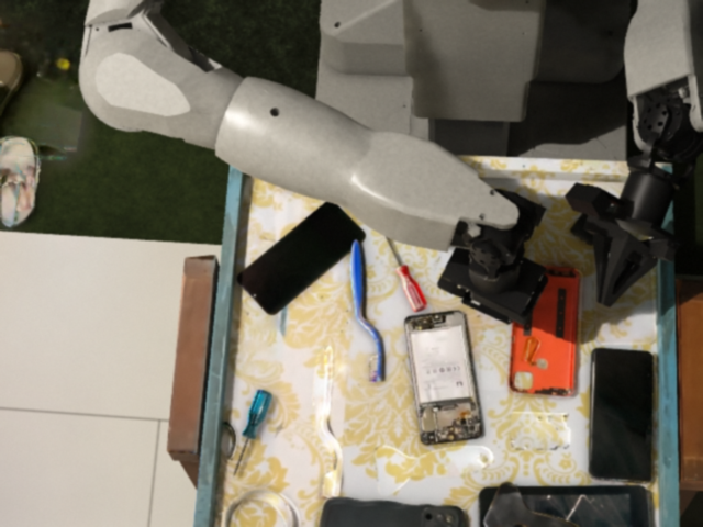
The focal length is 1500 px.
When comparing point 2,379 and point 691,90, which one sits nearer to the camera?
point 691,90

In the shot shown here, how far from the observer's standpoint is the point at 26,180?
2.63 meters

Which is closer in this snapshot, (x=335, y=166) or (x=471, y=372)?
(x=335, y=166)

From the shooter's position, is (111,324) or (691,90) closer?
(691,90)

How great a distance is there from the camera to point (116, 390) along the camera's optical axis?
2.35 m

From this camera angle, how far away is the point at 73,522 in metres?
2.27

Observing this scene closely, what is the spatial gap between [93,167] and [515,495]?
47.22 inches

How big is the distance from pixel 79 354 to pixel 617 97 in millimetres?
951

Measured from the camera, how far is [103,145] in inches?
105.36

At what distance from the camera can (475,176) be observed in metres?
1.59

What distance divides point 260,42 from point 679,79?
3.757ft

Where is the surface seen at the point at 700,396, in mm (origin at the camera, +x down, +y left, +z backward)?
(159, -417, -1789)

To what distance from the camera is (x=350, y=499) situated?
1.77 metres

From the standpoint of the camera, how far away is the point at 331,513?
176.0cm

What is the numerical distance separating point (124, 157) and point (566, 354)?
1109 mm

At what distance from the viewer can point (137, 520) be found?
7.431ft

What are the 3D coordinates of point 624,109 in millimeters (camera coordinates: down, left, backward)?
(-246, -435, -2388)
